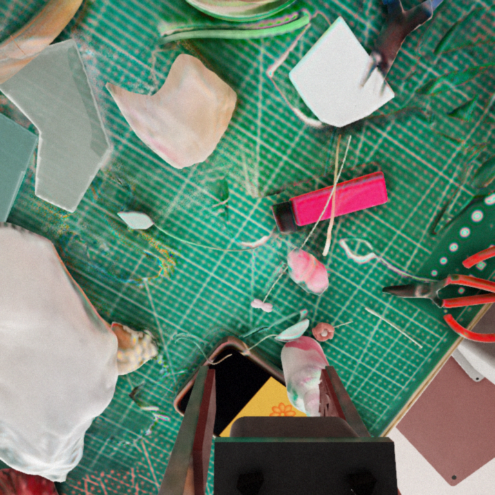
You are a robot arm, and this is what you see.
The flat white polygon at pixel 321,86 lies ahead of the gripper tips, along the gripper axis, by 11.4 cm.
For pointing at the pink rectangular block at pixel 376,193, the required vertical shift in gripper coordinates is up.
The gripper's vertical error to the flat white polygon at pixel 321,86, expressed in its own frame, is 14.9 cm up.
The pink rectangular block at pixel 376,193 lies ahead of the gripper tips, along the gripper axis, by 10.3 cm.
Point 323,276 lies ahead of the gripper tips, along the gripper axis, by 9.3 cm.
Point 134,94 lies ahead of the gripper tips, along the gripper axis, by 6.5 cm.
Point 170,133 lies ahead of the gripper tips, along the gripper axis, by 7.3 cm.
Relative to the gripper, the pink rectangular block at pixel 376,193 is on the right.
